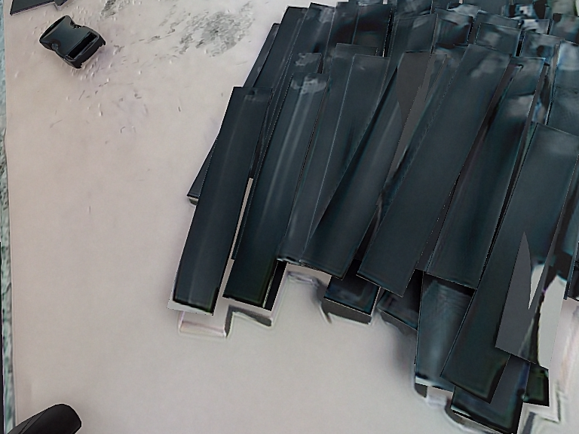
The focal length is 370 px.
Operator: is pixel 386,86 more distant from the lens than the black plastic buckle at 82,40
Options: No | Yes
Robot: No
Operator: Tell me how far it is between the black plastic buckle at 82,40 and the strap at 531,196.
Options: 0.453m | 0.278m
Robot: 0.278m
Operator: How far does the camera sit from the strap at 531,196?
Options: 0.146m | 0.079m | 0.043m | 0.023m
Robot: 0.146m
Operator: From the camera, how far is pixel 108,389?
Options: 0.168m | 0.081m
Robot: 0.168m
